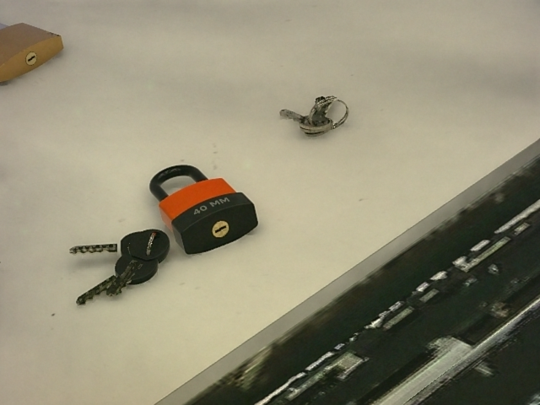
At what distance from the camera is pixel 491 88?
1.110 m

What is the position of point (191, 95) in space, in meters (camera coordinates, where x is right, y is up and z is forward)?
(-0.052, 0.070, 1.166)

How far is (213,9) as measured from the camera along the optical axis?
1.276 meters

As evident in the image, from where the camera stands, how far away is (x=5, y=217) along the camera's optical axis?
106.7 cm

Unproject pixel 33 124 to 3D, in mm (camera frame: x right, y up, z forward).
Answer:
(-156, 52, 1166)

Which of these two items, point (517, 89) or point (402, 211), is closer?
point (402, 211)

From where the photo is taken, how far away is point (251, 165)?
1.074 metres

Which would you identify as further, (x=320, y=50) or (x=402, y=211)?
(x=320, y=50)

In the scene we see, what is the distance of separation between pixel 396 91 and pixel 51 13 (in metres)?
0.317

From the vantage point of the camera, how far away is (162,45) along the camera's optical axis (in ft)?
4.060

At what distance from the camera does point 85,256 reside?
3.328 ft

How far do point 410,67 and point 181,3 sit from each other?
21.9cm

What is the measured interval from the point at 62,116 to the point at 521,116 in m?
0.306

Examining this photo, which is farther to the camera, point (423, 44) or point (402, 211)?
point (423, 44)

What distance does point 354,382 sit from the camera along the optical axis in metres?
0.870

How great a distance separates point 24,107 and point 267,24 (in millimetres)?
182

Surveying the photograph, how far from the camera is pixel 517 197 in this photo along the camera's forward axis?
1016 mm
